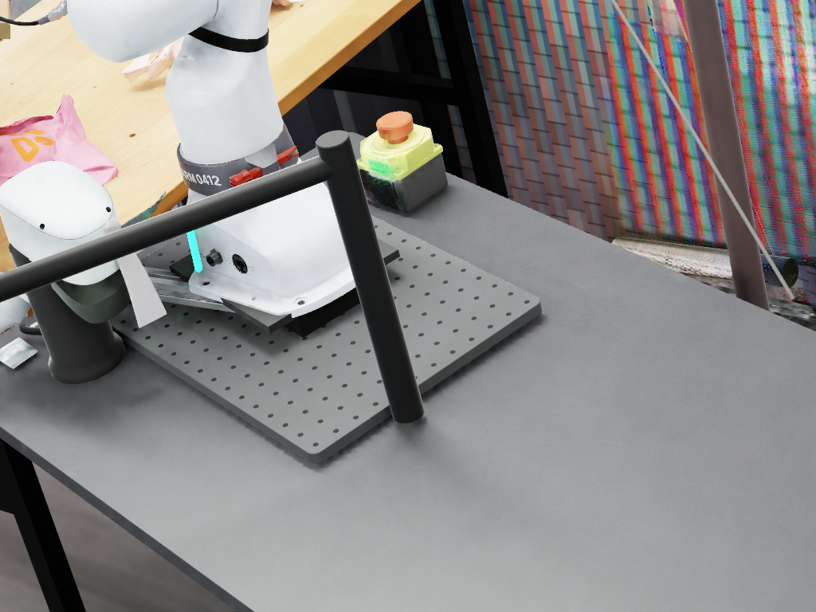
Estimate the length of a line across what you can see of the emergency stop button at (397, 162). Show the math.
Actual span ~ 9.8 cm
Opposite edges: (376, 131), (424, 201)
Apparent span = sqrt((424 - 376)**2 + (201 - 131)**2) = 85 px
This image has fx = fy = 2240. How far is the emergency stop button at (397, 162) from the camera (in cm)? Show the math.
Depth = focal length * actual span / apparent span = 2240 * 9.8 / 85 = 258.3 cm
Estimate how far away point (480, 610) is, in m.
1.945
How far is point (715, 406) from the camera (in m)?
2.111
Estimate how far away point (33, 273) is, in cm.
198.1
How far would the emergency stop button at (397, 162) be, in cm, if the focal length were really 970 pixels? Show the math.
Depth = focal length * actual span / apparent span = 970 * 9.8 / 85 = 111.8 cm
